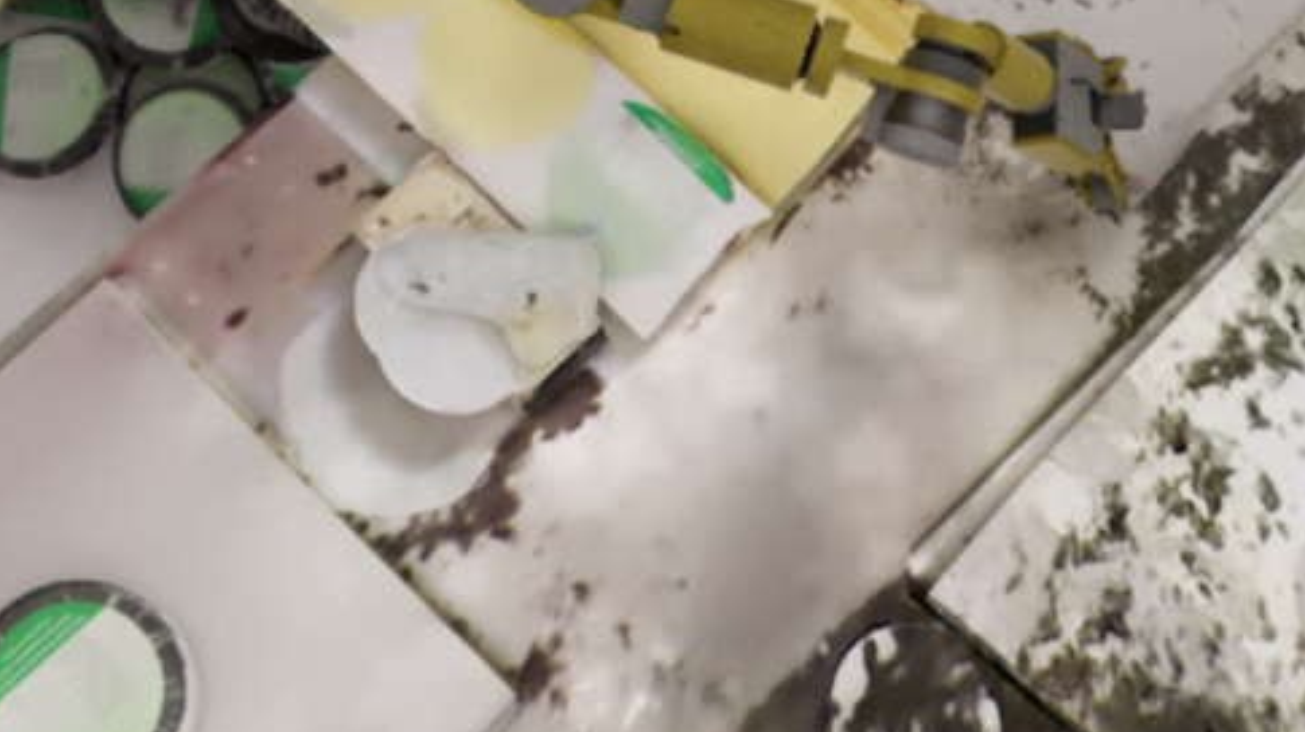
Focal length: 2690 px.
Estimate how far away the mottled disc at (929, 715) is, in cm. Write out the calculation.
Real size ≈ 14.8 cm
Opposite edges: (828, 715), (1009, 715)
Apparent size = 1009 - 828 = 181 px
Depth = focal length · real size / apparent size = 2690 · 14.8 / 181 = 220.0 cm
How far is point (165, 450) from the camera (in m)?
2.283
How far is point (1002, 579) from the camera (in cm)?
223.3
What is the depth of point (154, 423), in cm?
229.0
